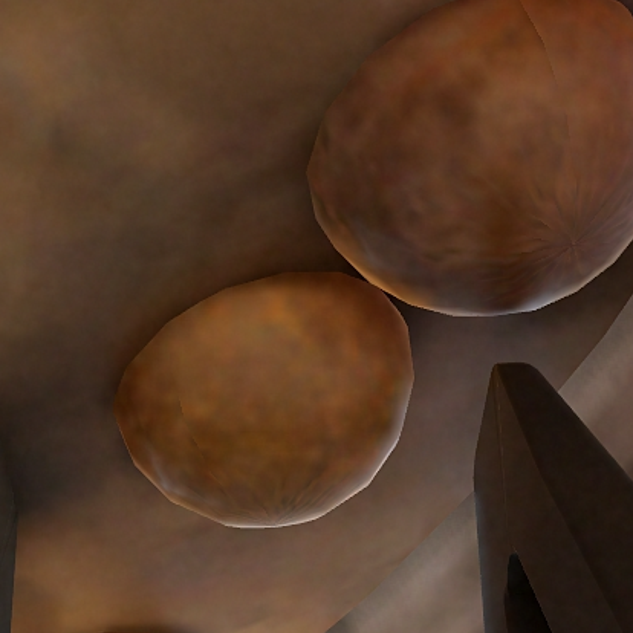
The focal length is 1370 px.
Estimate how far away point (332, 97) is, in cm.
9.3
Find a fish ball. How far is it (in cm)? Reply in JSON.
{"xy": [201, 424], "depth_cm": 10.4}
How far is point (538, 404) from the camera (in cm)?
10.0
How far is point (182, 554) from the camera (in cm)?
13.3
